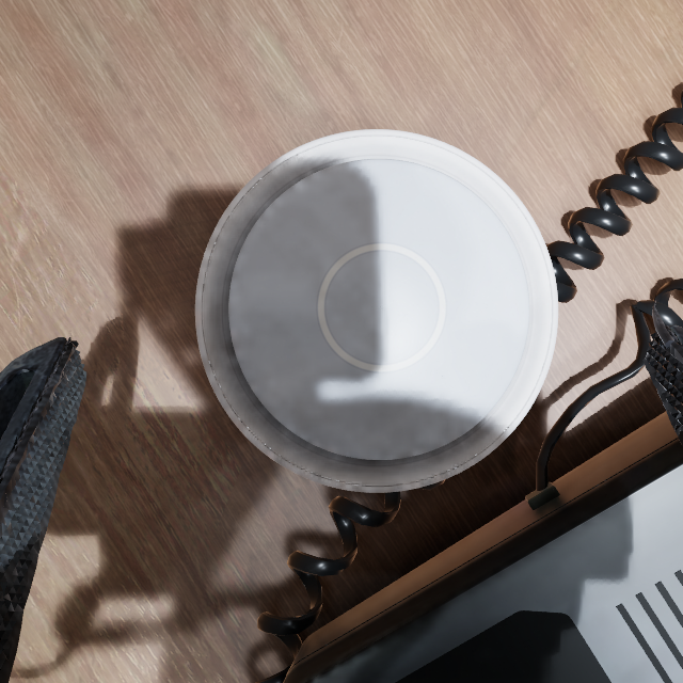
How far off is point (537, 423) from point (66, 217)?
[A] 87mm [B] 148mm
[B]
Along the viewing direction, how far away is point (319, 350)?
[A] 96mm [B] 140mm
[B]
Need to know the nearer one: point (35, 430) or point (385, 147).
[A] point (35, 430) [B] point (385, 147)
[A]
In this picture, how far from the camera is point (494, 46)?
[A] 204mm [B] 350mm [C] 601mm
[A]
